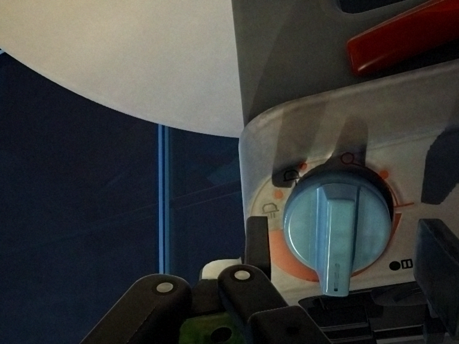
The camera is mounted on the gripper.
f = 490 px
How much left-right adjustment before the fingers are lined up with the spot at pixel (420, 154)? 31 mm right.
L/R offset to the spot at pixel (242, 76) from the tips? 34 mm left.
In end-effector terms, how much left/right and up/down until the tool tip points at the spot at pixel (382, 19)? 33 mm right and 71 mm up.
How far forward is the spot at pixel (382, 19), measured from the fingertips along where the gripper points? 95 mm.
How far away along the pointing direction is the spot at pixel (242, 76) from the gripper fingertips? 95 mm.
